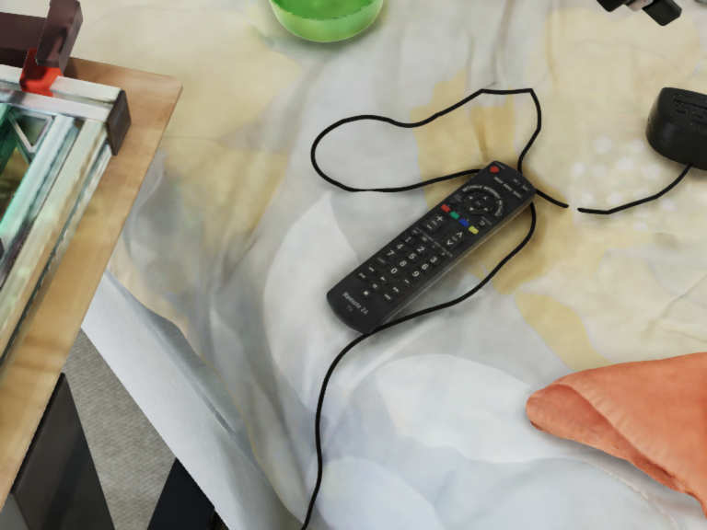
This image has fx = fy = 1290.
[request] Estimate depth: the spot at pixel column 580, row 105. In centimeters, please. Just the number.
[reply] 118.8
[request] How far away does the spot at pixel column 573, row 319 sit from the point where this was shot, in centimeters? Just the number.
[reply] 105.3
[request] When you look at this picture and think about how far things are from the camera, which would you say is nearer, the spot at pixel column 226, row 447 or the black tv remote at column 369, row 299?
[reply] black tv remote at column 369, row 299
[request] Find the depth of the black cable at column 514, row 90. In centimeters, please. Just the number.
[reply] 111.3
